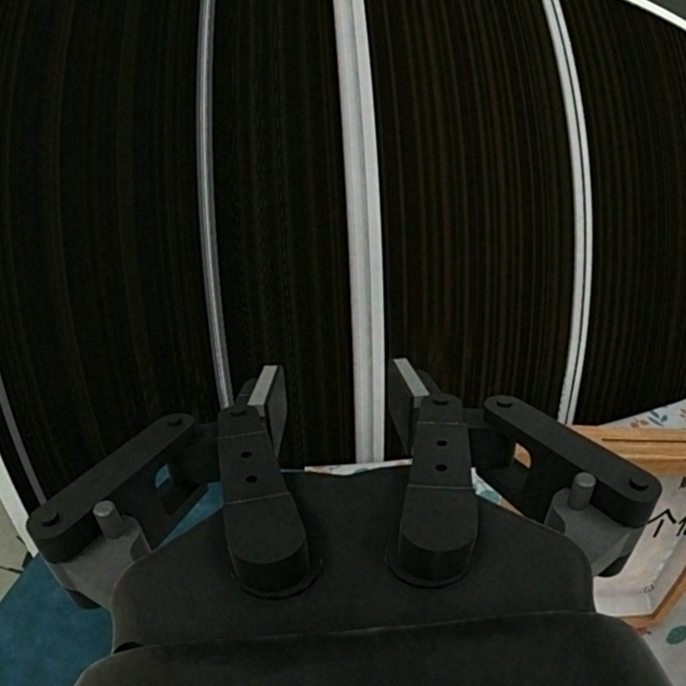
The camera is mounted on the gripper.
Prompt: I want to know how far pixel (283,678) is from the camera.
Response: The estimated depth of pixel (283,678) from the camera is 0.017 m.

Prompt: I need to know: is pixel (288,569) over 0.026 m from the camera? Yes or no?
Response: Yes

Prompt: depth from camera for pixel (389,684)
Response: The distance between the lens and pixel (389,684) is 0.016 m.

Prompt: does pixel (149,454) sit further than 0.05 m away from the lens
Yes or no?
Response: Yes

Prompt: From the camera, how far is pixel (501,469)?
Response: The depth of pixel (501,469) is 0.103 m.

